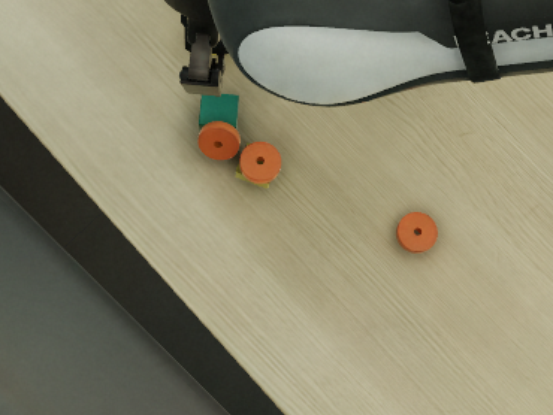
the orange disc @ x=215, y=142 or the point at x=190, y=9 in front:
the point at x=190, y=9
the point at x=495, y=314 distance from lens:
68.3 centimeters
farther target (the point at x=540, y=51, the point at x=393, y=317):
the point at x=393, y=317
